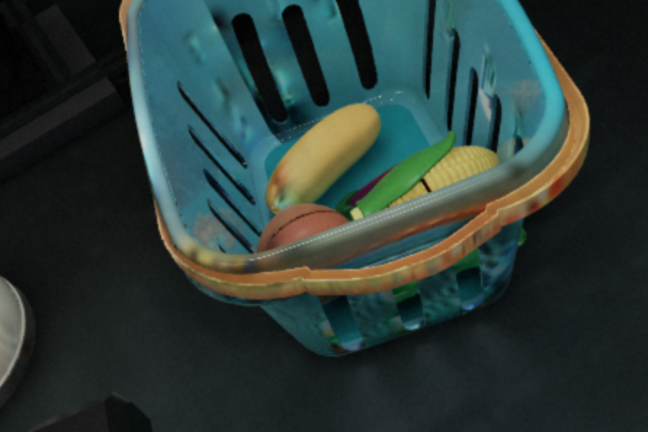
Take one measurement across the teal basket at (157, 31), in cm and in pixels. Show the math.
True size ≈ 19.0 cm
Opposite edges: (161, 234), (524, 9)
Size in the image = √((524 - 161)² + (234 - 9)²) = 427 px
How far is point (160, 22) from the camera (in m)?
0.560
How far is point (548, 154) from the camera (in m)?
0.394
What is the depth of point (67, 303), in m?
0.605
